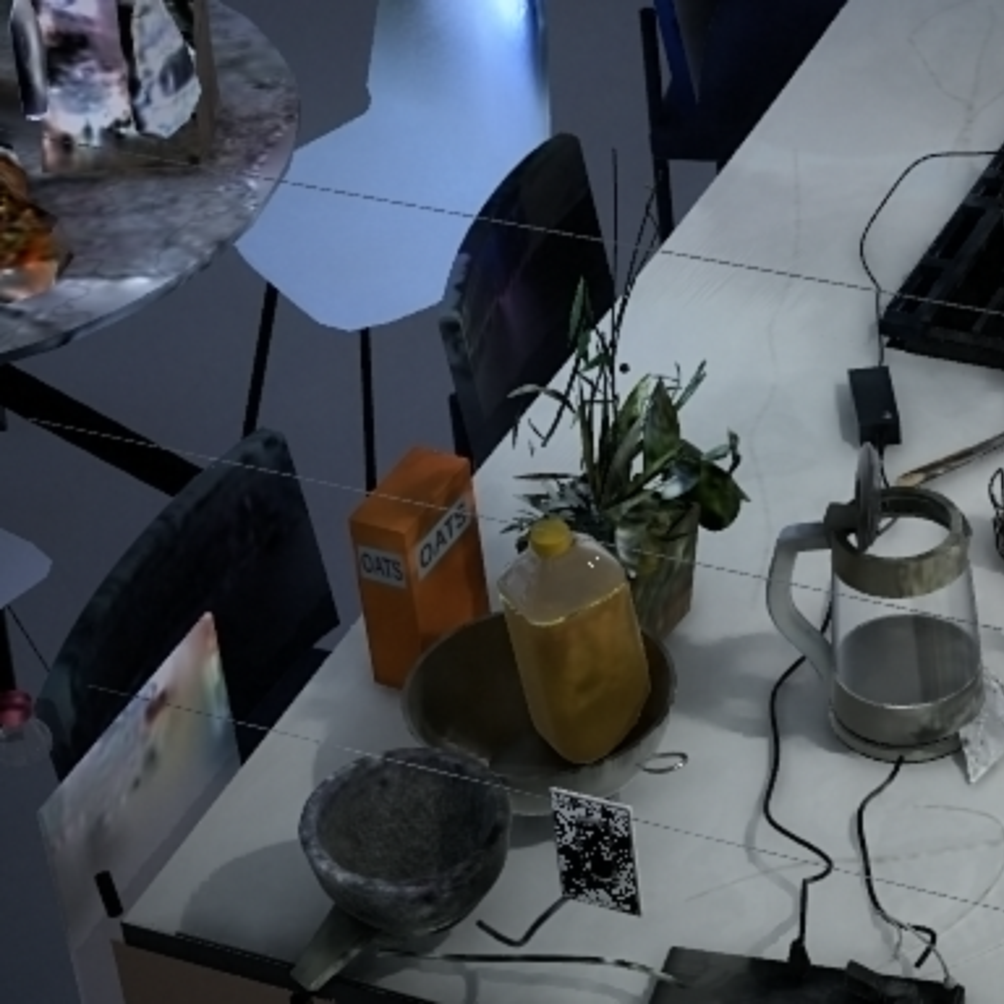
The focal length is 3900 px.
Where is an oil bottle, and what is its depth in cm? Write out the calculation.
Pixel: (558, 594)
Edges: (515, 654), (637, 623)
Apparent size = sqrt((637 - 515)^2 + (654 - 623)^2) = 126 px
True size ≈ 12.5 cm
Depth = focal length * true size / apparent size = 3900 * 12.5 / 126 = 386.9 cm
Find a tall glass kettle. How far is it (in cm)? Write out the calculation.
Pixel: (913, 704)
Edges: (803, 523), (985, 699)
Apparent size = sqrt((985 - 803)^2 + (699 - 523)^2) = 253 px
True size ≈ 25.9 cm
Depth = focal length * true size / apparent size = 3900 * 25.9 / 253 = 399.2 cm
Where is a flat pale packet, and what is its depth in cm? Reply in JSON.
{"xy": [1000, 717], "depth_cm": 388.4}
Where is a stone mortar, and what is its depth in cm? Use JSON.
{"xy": [403, 864], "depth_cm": 371.9}
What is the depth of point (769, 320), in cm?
450.1
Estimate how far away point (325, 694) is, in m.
4.016
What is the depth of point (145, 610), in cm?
416.2
